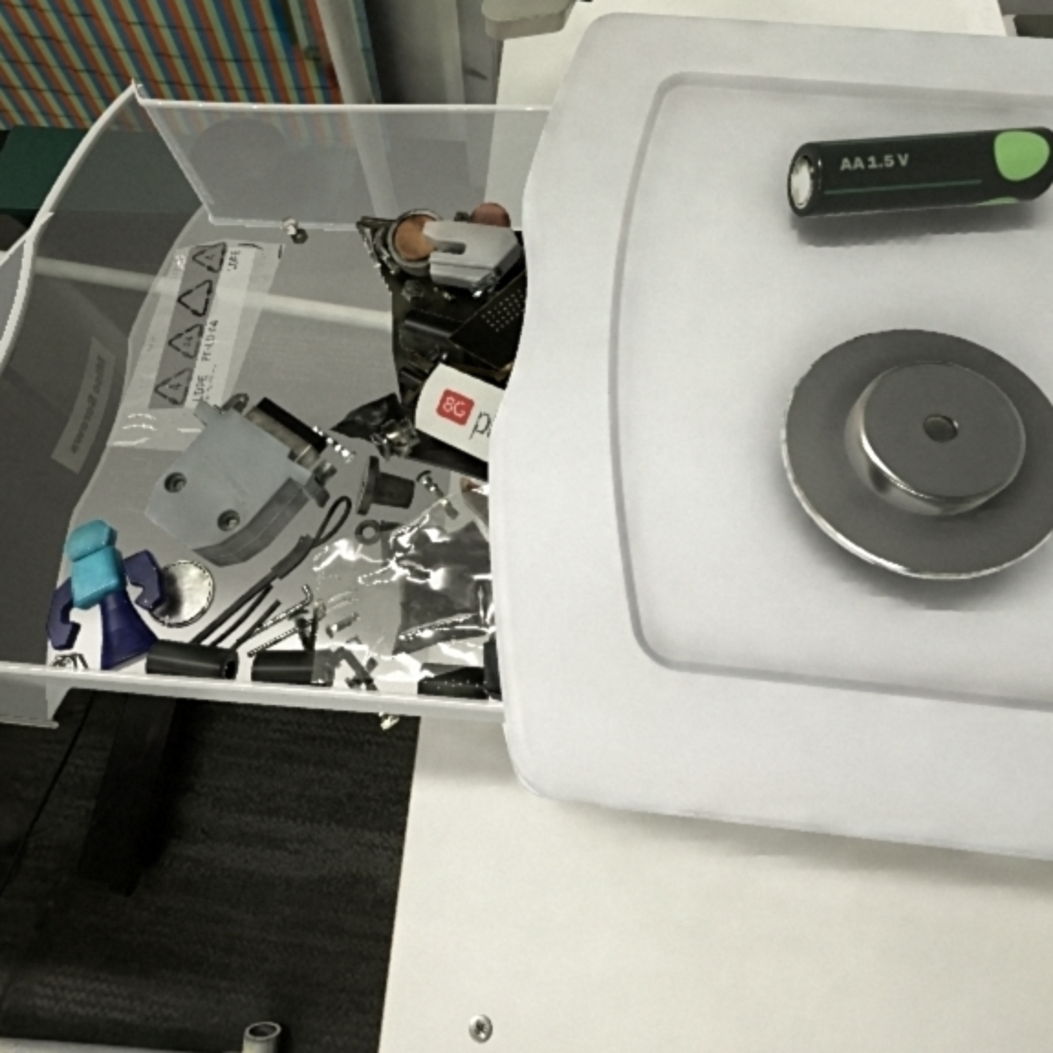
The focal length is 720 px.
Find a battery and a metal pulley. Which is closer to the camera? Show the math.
Battery: at (876, 184), depth ≈ 14.0 cm
Metal pulley: at (901, 469), depth ≈ 11.0 cm
Comparison: 11.0 < 14.0
Answer: metal pulley
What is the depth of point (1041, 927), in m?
0.248
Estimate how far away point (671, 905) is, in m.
0.253
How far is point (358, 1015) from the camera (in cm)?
89.4
